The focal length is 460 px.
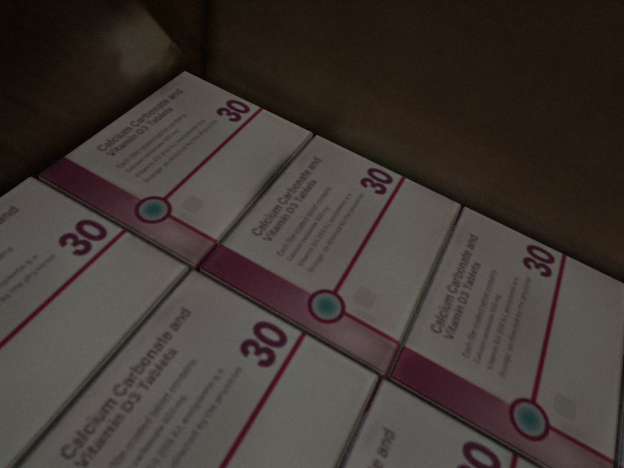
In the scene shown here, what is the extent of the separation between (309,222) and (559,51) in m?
0.072

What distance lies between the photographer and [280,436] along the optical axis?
92 millimetres

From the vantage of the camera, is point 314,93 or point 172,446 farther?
point 314,93

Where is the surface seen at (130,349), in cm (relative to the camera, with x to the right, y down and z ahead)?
(-3.8, 2.4, 9.8)

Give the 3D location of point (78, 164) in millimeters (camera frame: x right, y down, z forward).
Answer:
(-63, -19, 126)

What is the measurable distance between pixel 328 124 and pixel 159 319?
3.47 inches

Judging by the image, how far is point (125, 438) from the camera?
0.088 metres

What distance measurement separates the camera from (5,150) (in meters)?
0.114

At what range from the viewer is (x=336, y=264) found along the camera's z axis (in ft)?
0.391

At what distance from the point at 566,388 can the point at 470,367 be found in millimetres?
23

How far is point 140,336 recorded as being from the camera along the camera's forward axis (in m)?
0.100

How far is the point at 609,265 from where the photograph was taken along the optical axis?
13.6 centimetres

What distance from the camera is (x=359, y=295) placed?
114mm

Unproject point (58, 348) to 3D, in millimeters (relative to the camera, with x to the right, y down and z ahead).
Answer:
(-52, 24, 96)

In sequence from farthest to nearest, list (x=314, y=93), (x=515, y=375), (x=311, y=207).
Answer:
(x=314, y=93)
(x=311, y=207)
(x=515, y=375)

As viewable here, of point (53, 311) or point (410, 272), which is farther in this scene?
point (410, 272)

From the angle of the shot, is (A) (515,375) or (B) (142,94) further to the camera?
(B) (142,94)

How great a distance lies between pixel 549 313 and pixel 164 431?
97 mm

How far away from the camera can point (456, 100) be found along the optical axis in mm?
128

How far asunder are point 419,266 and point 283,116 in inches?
3.05

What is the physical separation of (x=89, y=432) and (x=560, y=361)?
0.105 m

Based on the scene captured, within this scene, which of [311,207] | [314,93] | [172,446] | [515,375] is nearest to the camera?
[172,446]

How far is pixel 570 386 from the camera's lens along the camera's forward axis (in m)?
0.109
